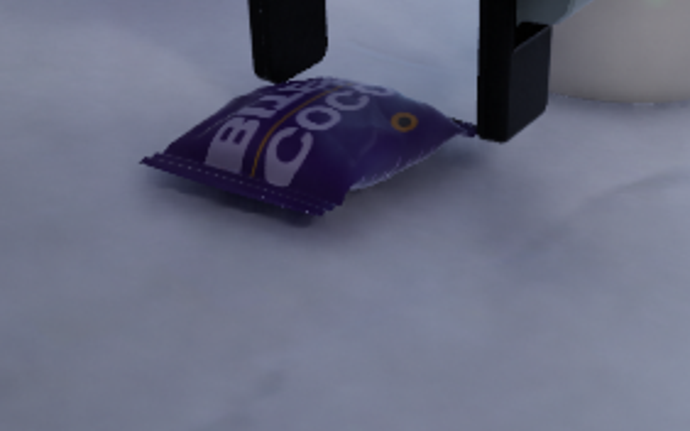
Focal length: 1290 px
At what distance from the camera does the purple wrapped candy near column 329, row 145 appear? Round it.
Approx. 25 centimeters.
If you measured straight from the spot at column 243, row 358 to the purple wrapped candy near column 329, row 145 with a ruler, what would you get? Round it.
Approx. 7 centimeters.
Would you say the spot at column 25, row 131 lies more than 10 centimeters from where the camera is?
Yes.
what depth is the spot at column 243, row 358 at
Round it.
Approx. 20 centimeters.
Find the distance between the spot at column 444, row 336 and the camera. Round it.
Approx. 21 centimeters.
How far does the camera sit from the spot at column 676, row 108? Round it.
Approx. 34 centimeters.
the spot at column 544, row 388 further from lens than the spot at column 390, row 189
No.
Depth to the spot at column 578, row 138, please. Round it.
Approx. 31 centimeters.
